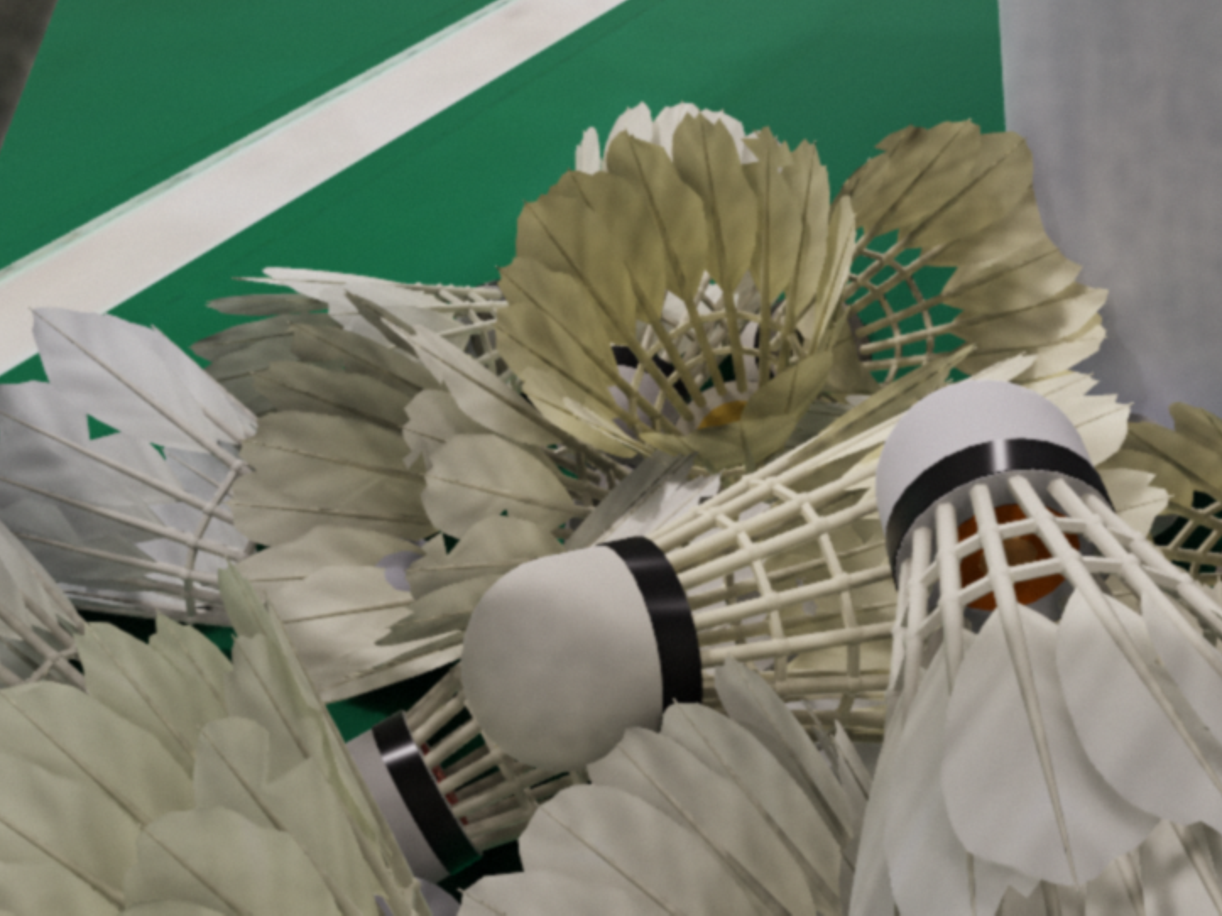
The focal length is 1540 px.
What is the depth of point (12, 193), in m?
0.449
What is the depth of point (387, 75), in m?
0.511
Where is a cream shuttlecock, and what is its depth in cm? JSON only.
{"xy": [595, 222], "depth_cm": 27.1}
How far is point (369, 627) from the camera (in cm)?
26.4
